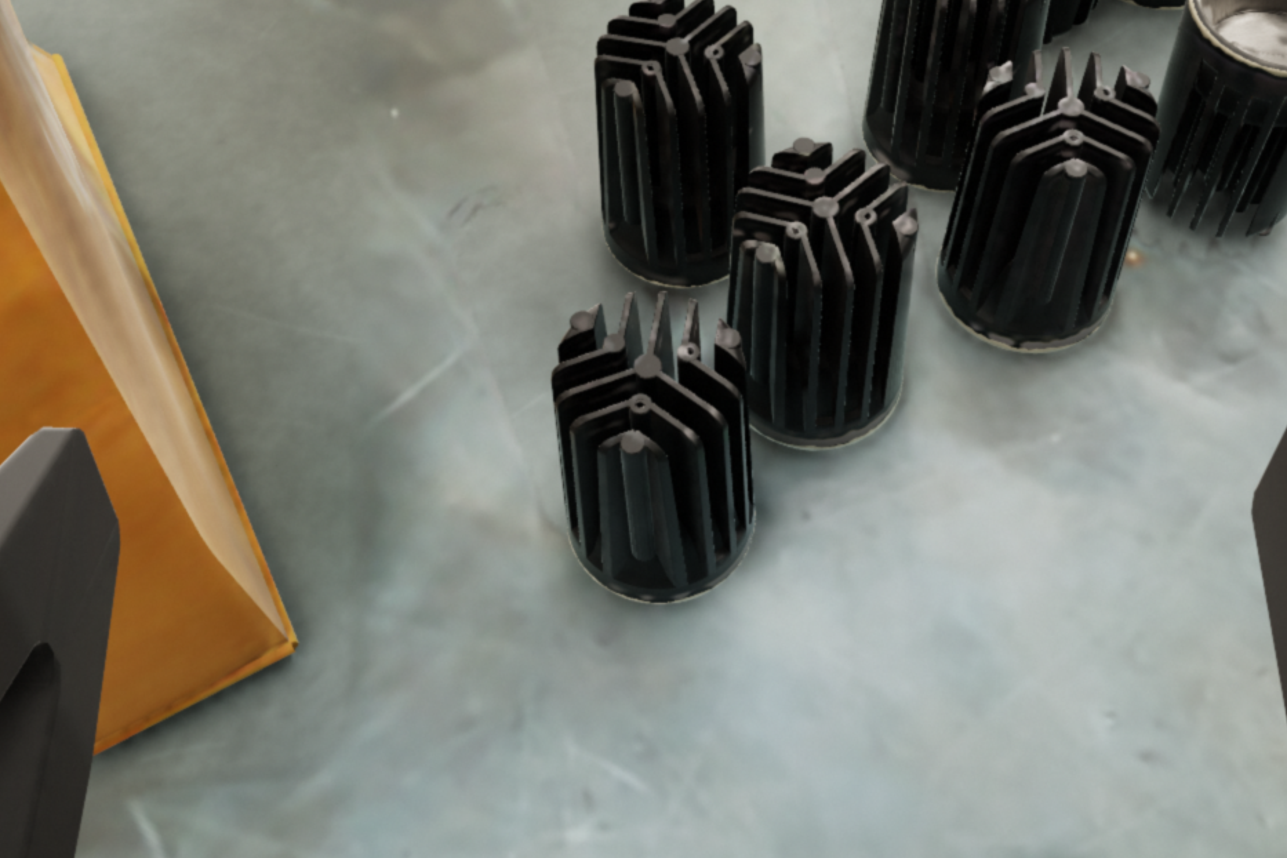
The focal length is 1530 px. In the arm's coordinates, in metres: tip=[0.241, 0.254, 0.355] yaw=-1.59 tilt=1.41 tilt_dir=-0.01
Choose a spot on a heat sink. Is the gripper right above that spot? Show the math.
Heat sink: at (817, 344)
Where the gripper would land: below the picture
Error right in the picture ≈ 0.030 m
Error up in the picture ≈ 0.143 m
Picture right, in the arm's axes = (cos(yaw), sin(yaw)) = (cos(-1.59), sin(-1.59)) = (-0.019, -1.000)
Picture up, in the arm's axes = (-sin(yaw), cos(yaw)) = (1.000, -0.019)
Move = error right × picture right + error up × picture up = 0.030 × (-0.019, -1.000) + 0.143 × (1.000, -0.019) = (0.142, -0.033) m
Target = tip + move = (0.241, 0.254) + (0.142, -0.033) = (0.383, 0.221) m
Length of the move = √(0.142² + (-0.033)²) = 0.146 m
Lined up (within 0.02 m)? 0.146 ≥ 0.02, so no
